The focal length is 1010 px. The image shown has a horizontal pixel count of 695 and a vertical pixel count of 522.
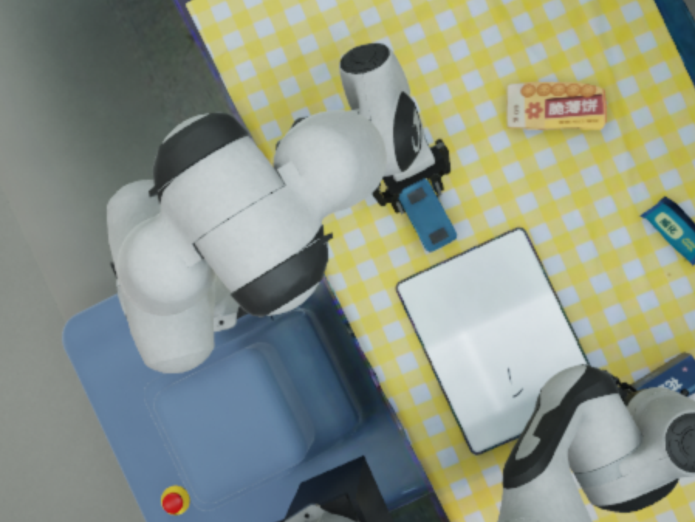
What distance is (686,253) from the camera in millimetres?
1623

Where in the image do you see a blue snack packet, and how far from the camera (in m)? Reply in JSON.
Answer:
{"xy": [691, 248], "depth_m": 1.620}

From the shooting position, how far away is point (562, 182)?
1646 millimetres

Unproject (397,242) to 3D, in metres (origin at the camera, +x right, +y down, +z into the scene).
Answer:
(0.081, -0.030, 1.658)

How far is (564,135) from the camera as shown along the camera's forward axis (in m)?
1.65

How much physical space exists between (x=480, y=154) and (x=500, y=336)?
29.7 centimetres

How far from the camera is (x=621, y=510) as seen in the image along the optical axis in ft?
4.10

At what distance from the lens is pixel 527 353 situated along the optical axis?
1.64 metres

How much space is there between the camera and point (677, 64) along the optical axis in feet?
5.38

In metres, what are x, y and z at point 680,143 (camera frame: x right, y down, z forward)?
(0.529, -0.188, 1.638)

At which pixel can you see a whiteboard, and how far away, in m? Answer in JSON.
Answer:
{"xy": [520, 333], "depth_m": 1.642}

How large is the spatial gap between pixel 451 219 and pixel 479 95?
0.21 meters

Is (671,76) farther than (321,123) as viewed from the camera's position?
Yes

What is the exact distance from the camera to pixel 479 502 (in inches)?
64.85

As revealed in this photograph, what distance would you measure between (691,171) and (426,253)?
437mm

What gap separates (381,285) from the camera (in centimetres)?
165.9

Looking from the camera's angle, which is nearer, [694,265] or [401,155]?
[401,155]

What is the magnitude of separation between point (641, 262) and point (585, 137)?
218mm

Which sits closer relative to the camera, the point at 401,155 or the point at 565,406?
the point at 565,406
